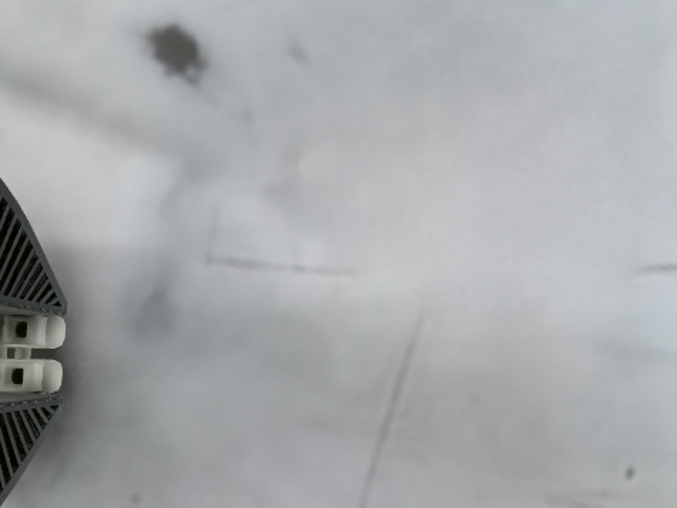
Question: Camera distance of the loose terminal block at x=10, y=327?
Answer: ~183 mm

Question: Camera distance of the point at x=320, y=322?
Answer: ~197 mm

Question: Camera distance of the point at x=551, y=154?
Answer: ~199 mm

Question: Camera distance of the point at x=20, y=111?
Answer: ~210 mm

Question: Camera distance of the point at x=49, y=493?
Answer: ~197 mm

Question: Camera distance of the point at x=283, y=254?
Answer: ~200 mm

